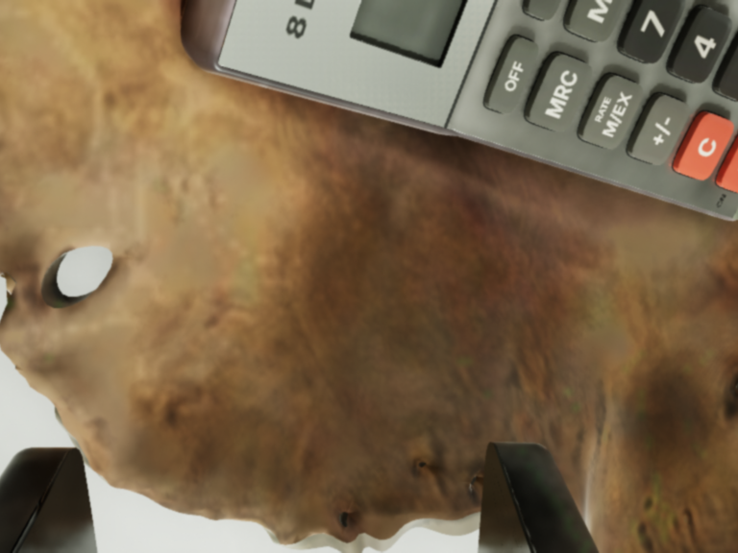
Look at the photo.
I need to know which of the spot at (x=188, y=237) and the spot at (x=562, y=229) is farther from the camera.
The spot at (x=562, y=229).
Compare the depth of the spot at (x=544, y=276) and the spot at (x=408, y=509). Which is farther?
The spot at (x=544, y=276).
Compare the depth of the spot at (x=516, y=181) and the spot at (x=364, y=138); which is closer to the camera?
The spot at (x=364, y=138).
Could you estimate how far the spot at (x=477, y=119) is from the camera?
15.6 cm.
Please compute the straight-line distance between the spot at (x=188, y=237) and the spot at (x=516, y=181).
8.4 cm.
